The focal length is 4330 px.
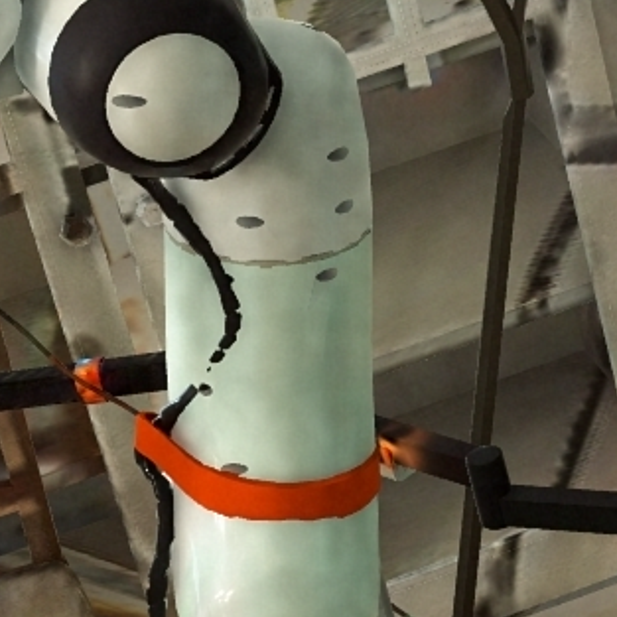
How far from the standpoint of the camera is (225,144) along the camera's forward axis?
215.1 centimetres

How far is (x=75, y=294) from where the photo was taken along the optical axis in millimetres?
4040

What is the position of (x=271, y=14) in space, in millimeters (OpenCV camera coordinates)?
(-34, -269, 3983)

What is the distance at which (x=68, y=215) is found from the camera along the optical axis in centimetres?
400.3

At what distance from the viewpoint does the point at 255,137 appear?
7.186 ft

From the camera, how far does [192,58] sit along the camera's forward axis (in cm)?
211.7

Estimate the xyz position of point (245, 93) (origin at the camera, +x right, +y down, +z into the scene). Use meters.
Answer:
(-0.031, -0.106, 2.140)

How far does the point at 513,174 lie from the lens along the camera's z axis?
395.6 centimetres

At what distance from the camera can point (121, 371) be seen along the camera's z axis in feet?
10.079

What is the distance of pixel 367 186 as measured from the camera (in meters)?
2.269

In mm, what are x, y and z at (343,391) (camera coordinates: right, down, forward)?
(19, 44, 2290)

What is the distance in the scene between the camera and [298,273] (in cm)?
224.9
